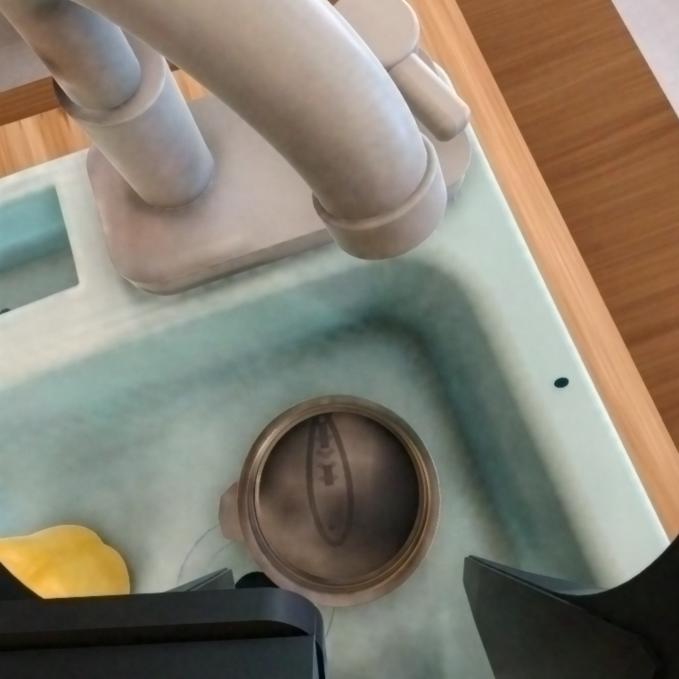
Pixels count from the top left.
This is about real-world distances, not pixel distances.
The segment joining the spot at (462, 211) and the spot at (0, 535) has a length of 21 cm.
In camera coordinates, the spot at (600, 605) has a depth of 8 cm.
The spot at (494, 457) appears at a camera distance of 16 cm.
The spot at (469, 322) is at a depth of 15 cm.
